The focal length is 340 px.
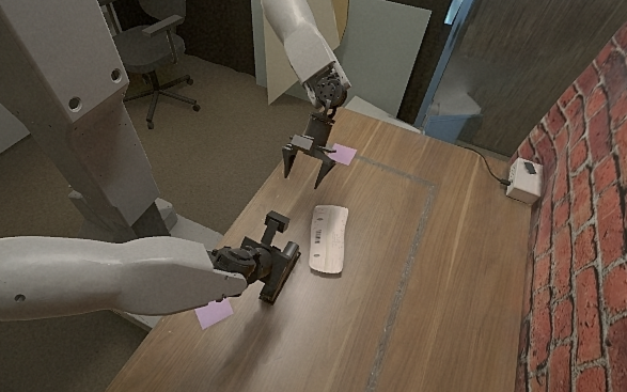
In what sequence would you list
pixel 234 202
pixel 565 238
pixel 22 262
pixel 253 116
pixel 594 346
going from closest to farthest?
pixel 22 262, pixel 594 346, pixel 565 238, pixel 234 202, pixel 253 116

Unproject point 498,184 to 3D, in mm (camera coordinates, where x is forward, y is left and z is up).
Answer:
(1089, -566, 37)

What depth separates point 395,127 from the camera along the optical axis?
1224mm

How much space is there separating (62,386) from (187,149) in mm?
1477

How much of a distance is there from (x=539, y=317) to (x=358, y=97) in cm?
196.8

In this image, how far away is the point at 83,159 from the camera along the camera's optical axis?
80.2 cm

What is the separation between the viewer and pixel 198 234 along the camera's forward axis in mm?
1591

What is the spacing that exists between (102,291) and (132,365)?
1.215 feet

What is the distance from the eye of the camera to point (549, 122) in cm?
113.4

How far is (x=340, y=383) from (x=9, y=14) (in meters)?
0.90

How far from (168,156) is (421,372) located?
203.1 centimetres

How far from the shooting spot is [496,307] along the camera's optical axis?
838 mm

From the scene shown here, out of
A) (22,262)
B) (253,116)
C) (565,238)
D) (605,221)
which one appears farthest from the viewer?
(253,116)

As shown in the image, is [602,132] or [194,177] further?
[194,177]

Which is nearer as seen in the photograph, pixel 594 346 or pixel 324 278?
pixel 594 346

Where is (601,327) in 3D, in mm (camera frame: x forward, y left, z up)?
(578, -459, -211)

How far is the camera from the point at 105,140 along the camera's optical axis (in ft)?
2.77

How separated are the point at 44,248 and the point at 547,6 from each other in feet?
7.61

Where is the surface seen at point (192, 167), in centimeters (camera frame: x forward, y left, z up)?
(217.7, 81.2, 19.2)

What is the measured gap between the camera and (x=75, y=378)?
1380mm

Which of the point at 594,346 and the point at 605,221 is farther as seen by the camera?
the point at 605,221

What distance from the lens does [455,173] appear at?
43.46 inches

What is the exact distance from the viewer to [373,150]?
1.14 m
